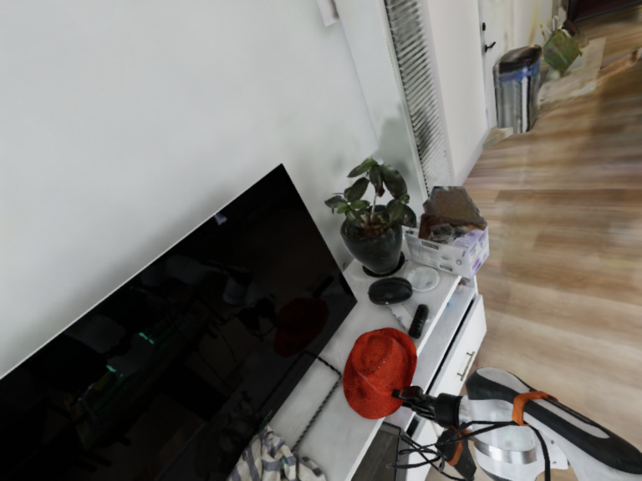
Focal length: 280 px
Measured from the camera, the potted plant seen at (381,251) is 98.8 cm away.
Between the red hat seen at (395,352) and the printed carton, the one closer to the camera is the red hat.
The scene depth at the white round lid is 102.6 cm.
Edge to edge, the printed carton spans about 27.0 cm.
